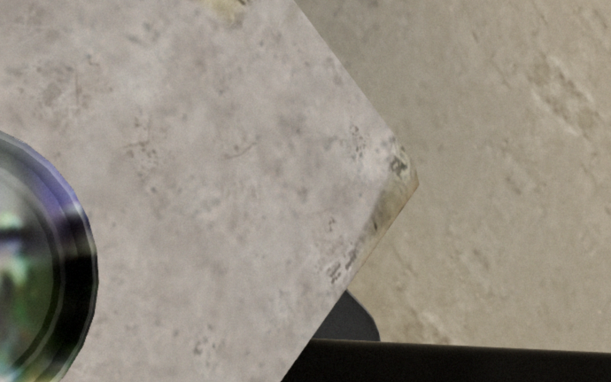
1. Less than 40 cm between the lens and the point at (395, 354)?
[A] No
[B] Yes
[A]
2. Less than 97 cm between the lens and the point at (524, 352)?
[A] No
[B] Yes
[B]
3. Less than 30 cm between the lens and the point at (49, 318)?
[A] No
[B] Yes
[B]
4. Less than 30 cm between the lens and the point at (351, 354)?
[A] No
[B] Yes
[A]
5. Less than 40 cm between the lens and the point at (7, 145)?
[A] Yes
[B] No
[A]
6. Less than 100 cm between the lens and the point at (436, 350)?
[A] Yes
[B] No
[A]
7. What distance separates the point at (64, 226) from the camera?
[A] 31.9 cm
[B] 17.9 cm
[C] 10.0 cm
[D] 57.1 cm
[B]
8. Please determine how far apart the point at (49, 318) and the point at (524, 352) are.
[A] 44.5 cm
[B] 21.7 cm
[A]
